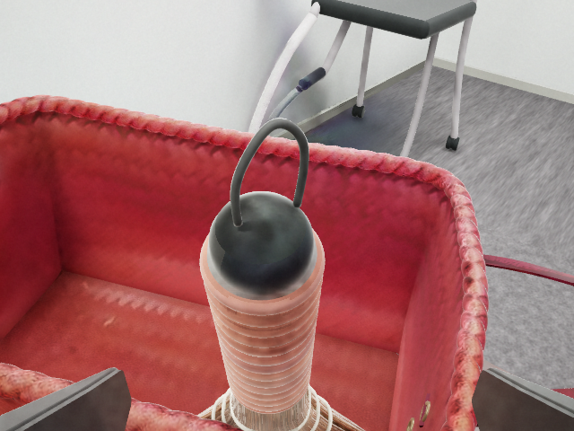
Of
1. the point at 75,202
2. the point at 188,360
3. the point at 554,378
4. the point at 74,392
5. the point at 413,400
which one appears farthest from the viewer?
the point at 554,378

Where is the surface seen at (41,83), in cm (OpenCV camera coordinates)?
(-61.5, -32.9, 140.1)

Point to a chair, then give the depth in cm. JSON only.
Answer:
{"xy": [433, 18], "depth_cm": 182.3}

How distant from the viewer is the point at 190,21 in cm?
172.1

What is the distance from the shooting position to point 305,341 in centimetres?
14.1

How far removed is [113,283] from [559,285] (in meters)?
1.56

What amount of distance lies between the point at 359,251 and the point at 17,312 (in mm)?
298

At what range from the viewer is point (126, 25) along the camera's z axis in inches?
60.48

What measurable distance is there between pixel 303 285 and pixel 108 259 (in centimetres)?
44.0

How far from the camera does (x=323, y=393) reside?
1.453 ft

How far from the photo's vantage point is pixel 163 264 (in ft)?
1.65

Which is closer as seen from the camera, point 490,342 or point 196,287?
point 196,287

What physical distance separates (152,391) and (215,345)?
0.07 metres

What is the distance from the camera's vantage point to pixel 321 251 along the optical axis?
0.12m

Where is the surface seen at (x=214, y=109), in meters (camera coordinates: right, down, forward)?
(-0.254, -0.371, 1.970)

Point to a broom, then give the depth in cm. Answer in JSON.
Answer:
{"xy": [244, 265], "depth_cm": 10.6}

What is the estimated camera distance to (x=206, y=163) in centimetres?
44.3

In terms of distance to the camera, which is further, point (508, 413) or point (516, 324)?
point (516, 324)

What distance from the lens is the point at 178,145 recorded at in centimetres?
44.4
